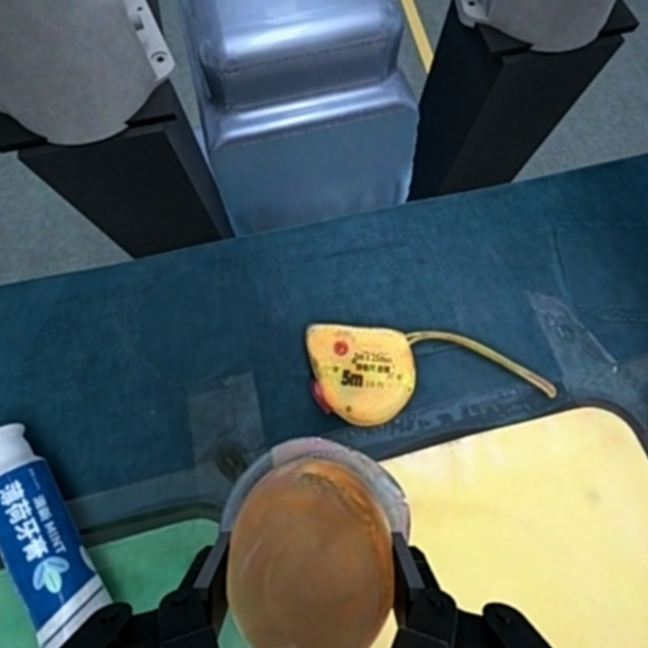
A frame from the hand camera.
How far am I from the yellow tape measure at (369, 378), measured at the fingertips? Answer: roughly 4.8 in
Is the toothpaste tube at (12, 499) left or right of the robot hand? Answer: Pretty sure it's left.
